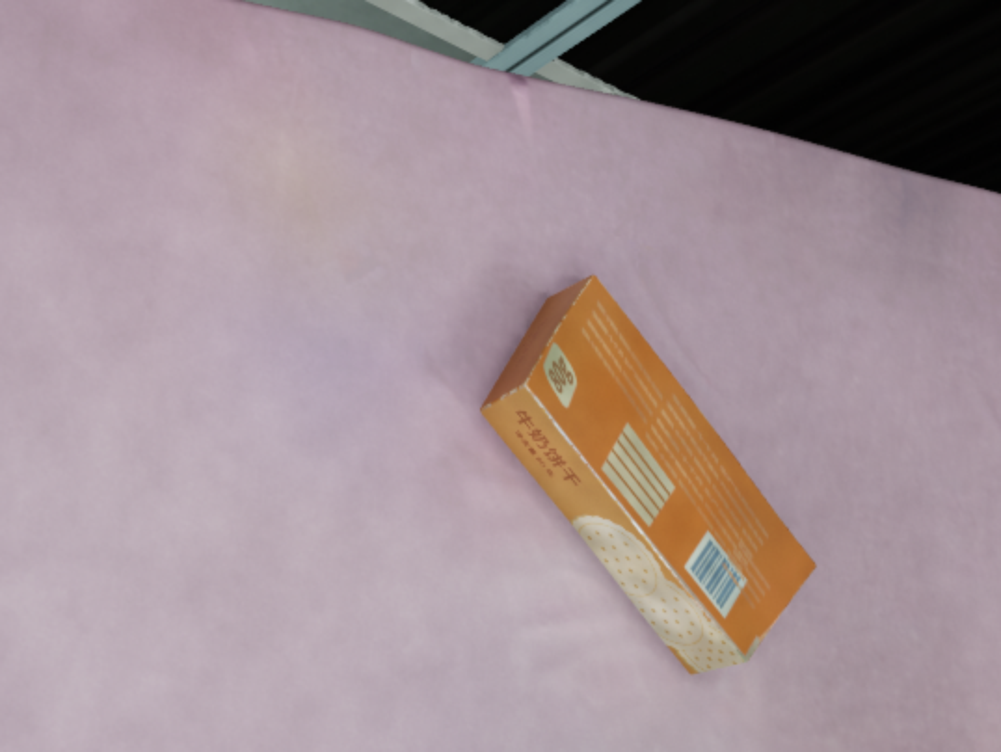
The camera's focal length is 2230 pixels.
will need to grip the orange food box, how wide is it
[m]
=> 0.10 m
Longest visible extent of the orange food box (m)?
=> 0.22 m
